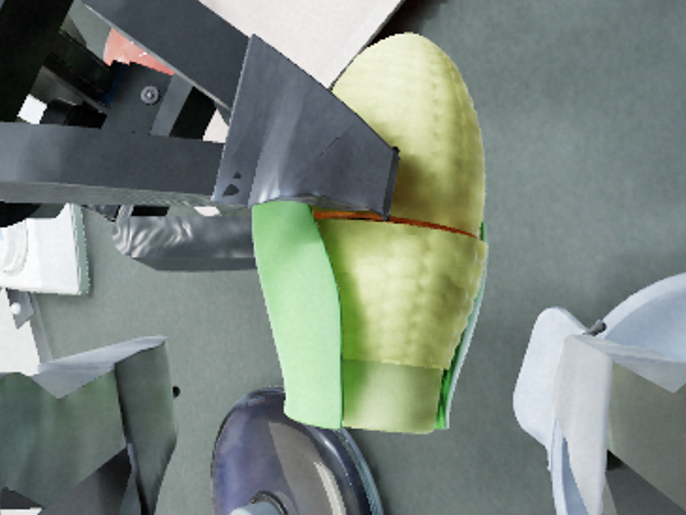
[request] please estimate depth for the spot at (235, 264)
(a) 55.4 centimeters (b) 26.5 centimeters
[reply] b
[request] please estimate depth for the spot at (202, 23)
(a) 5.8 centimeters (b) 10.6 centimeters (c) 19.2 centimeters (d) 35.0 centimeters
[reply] c
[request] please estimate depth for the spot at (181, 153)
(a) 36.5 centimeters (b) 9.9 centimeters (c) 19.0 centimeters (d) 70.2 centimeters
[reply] c
